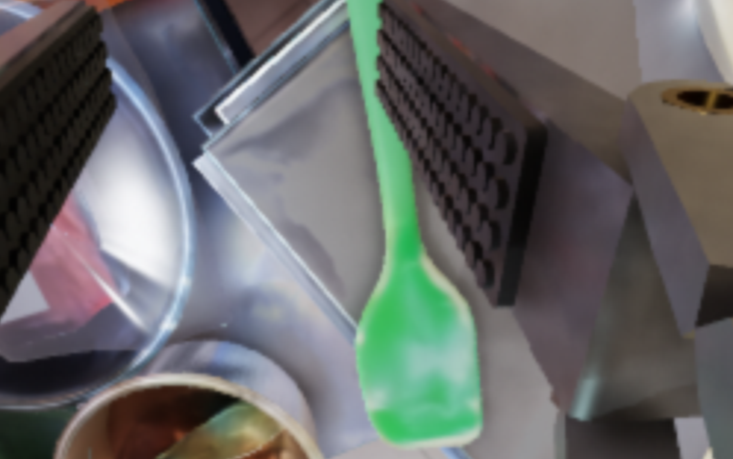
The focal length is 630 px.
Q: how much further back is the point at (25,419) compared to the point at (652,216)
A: 40.1 centimeters
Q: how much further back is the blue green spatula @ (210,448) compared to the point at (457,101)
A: 38.5 centimeters
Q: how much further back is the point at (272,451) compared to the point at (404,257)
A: 22.4 centimeters
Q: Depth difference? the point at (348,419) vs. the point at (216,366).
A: 8.2 centimeters
